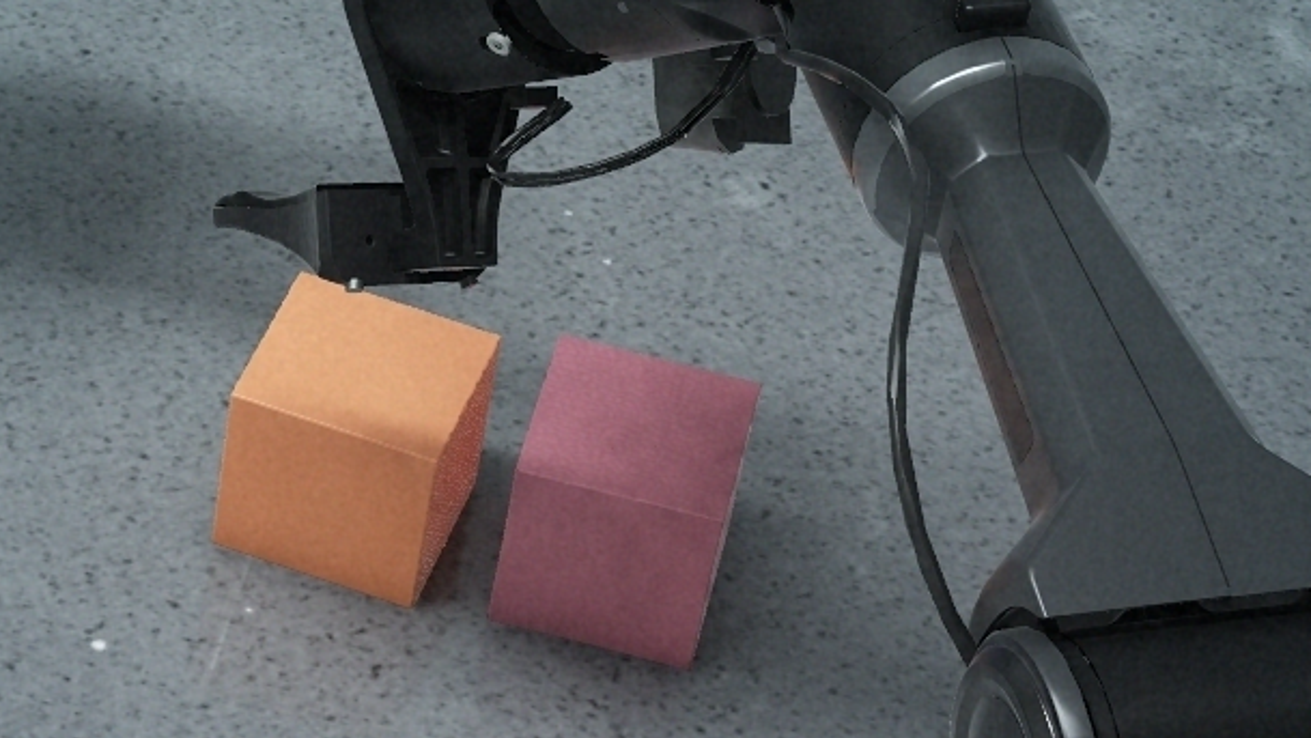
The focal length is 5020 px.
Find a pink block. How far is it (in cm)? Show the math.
Pixel: (664, 511)
Edges: (585, 643), (657, 357)
Size in pixels = sqrt((657 - 585)^2 + (643 - 357)^2) = 295 px
Physical size ≈ 8.5 cm
Depth = focal length * physical size / size in pixels = 5020 * 8.5 / 295 = 144.6 cm
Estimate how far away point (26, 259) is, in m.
1.53
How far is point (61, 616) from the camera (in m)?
1.43
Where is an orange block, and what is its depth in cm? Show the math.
Pixel: (367, 452)
Edges: (309, 573), (397, 303)
Size in pixels = sqrt((397 - 309)^2 + (573 - 303)^2) = 284 px
Physical size ≈ 8.2 cm
Depth = focal length * physical size / size in pixels = 5020 * 8.2 / 284 = 144.9 cm
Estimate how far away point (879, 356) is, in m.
1.55
